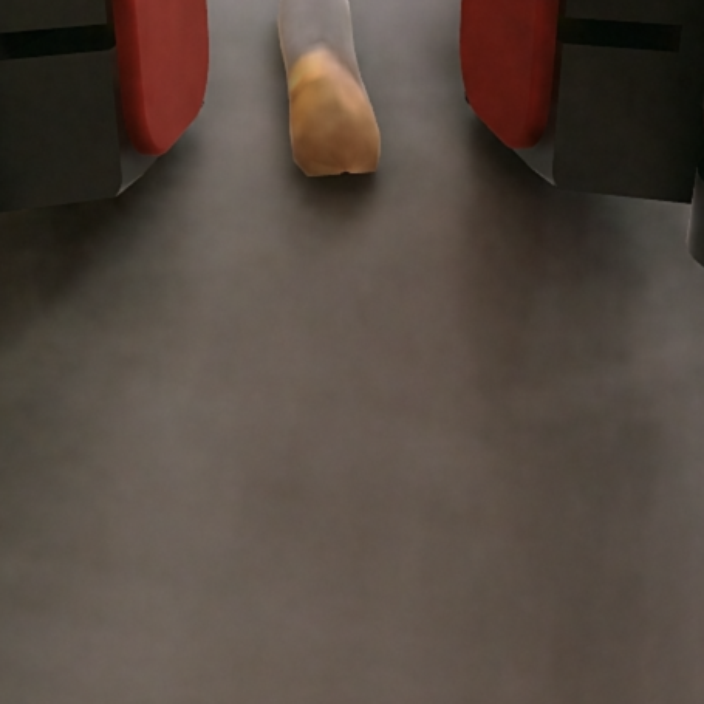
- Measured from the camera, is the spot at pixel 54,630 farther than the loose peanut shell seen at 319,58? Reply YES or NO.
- NO.
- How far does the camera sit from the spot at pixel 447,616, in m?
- Approx. 0.117 m.
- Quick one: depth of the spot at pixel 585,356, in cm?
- Approx. 14.0 cm.
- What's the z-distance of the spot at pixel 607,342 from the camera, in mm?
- Approx. 141 mm.
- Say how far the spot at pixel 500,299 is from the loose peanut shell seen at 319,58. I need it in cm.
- Approx. 4.8 cm.
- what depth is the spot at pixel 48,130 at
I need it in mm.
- Approx. 125 mm.
